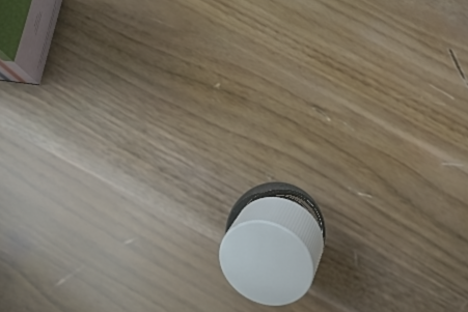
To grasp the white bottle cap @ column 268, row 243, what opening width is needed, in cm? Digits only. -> 3.6
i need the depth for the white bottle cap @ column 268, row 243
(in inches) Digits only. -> 6.8
